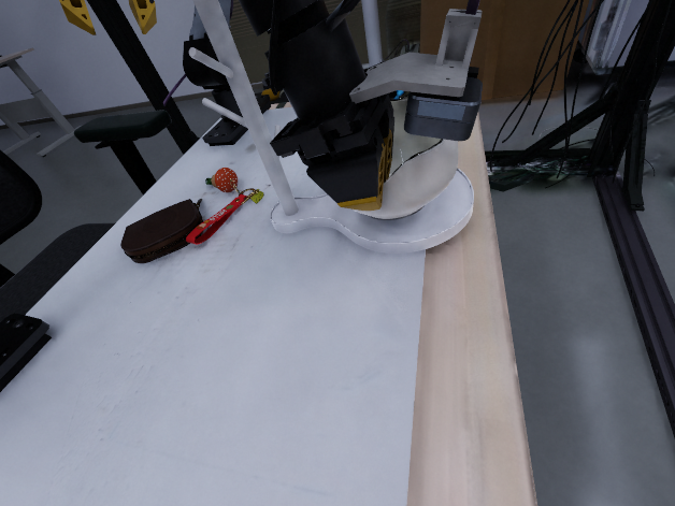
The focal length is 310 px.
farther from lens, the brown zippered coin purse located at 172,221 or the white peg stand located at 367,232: the brown zippered coin purse
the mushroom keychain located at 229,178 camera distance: 50 cm
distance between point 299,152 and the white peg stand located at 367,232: 14 cm
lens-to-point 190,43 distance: 59 cm
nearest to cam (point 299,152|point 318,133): point 318,133
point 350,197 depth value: 25 cm
